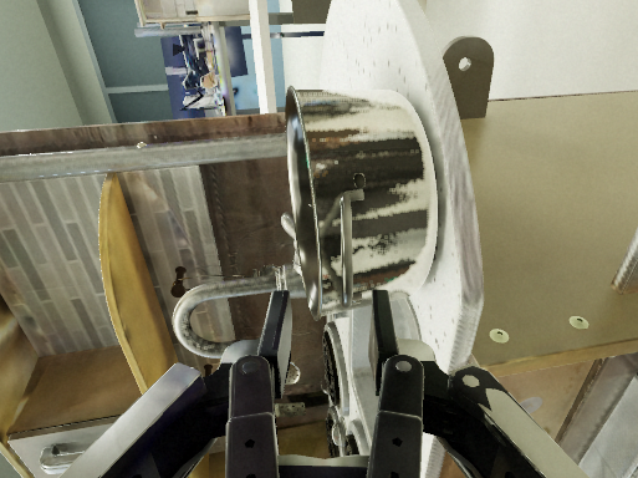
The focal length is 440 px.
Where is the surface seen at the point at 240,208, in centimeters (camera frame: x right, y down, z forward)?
(-10.1, -3.9, 58.6)

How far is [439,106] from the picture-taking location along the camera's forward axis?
0.684 feet

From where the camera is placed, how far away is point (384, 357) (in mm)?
139

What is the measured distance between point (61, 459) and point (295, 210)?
452 mm

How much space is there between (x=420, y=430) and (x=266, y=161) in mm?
481

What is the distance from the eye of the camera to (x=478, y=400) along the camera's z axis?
0.384 ft

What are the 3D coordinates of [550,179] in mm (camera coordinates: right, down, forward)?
(201, -51, 379)

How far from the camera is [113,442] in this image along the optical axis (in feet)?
0.36

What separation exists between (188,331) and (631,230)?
42.8cm

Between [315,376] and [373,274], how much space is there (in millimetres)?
632

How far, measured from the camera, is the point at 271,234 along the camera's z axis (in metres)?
0.62

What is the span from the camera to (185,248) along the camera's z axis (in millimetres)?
578

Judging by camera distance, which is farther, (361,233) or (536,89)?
(536,89)

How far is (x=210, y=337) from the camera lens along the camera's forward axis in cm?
66.9

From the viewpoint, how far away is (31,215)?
1.711 feet

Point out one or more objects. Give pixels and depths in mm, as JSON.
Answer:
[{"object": "tap spout", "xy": [213, 350], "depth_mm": 509}, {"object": "silver pot", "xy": [360, 242], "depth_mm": 199}]

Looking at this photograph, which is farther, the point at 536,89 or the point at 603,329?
the point at 536,89
